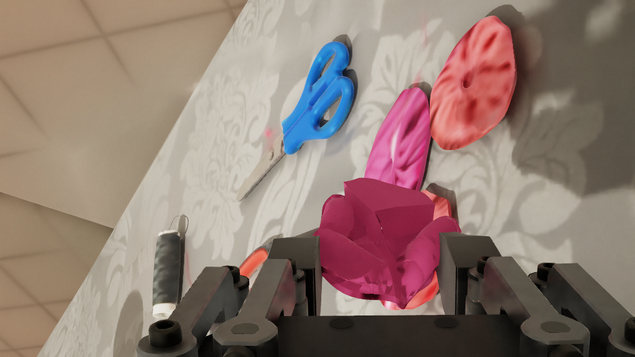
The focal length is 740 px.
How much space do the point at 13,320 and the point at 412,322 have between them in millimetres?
1005

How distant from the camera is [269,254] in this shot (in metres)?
0.189

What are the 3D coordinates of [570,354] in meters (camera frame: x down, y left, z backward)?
(0.028, -0.039, -0.116)

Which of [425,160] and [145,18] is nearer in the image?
[425,160]

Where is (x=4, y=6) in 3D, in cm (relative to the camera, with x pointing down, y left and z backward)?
(-13.3, 24.3, -57.6)

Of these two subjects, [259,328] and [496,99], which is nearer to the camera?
[259,328]

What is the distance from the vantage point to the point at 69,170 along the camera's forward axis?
72.0cm

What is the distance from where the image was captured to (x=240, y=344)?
0.399 feet

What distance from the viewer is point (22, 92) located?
64.4 centimetres

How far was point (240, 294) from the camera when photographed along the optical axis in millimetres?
165

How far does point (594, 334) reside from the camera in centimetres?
13.1

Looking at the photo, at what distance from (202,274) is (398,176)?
6.46 inches

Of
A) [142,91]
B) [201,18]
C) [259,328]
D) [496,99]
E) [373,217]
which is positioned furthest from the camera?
[142,91]

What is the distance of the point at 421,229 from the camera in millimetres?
230

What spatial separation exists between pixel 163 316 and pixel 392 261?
0.344m

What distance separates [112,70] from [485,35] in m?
0.421

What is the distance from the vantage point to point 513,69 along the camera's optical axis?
0.857ft
